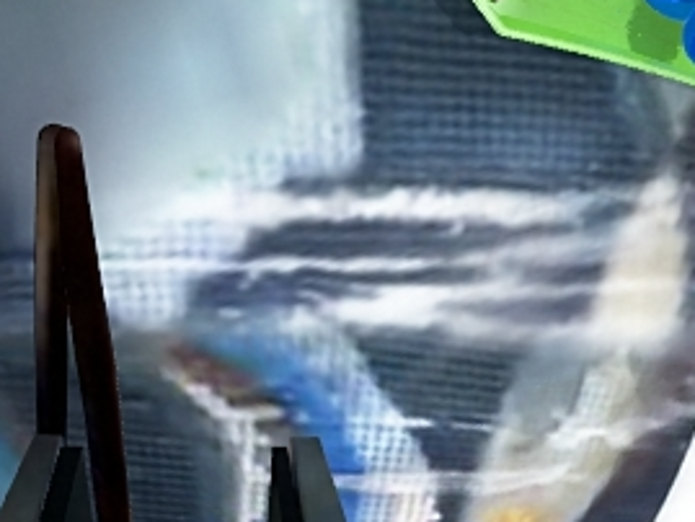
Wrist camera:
### How far would I have to move to get from the black tweezers @ [71, 295] to pixel [445, 29] in a straight line? Answer in cm.
7.9 centimetres

### Distance from camera to the black tweezers @ [71, 295]: does it exceed 5.6 centimetres?
yep

### Determine whether pixel [404, 373] is positioned at a distance of less than 24 centimetres from the camera.
yep

### How far into the scene is pixel [409, 471], counting from the camera? Answer in cm.
14.7 centimetres

### Can you tell if pixel [76, 94] is more than 20 centimetres away from the camera?
nope

### Compute the norm of the vector from pixel [427, 99] to pixel [76, 94]. Answer in cm.
5.9 centimetres

### For this image, determine the depth of pixel [445, 29]. Answer in cm.
11.3 centimetres

### What distance is pixel [125, 223] from the camera at? Answer in cm.
11.5 centimetres

